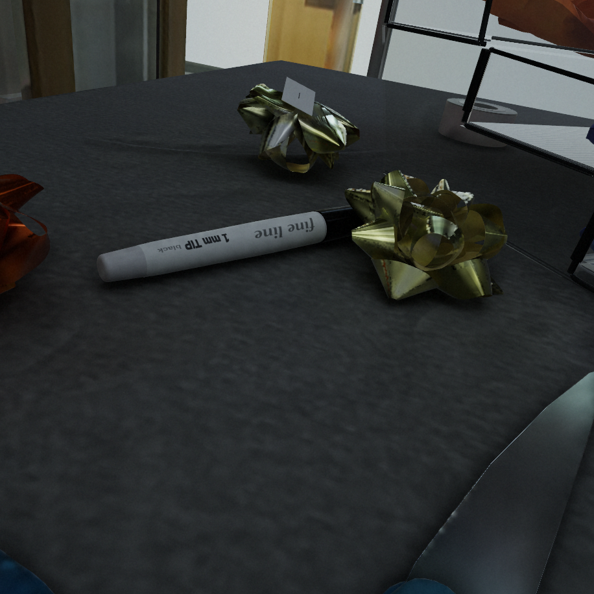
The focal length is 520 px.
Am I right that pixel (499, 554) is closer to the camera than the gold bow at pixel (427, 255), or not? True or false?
True.
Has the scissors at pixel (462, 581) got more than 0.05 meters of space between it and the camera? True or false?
True.
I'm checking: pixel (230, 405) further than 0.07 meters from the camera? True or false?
True.
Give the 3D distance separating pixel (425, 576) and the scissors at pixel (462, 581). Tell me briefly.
Roughly 0.006 meters.
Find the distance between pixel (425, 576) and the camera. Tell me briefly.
About 0.080 meters.
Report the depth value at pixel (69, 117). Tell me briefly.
About 0.306 meters.
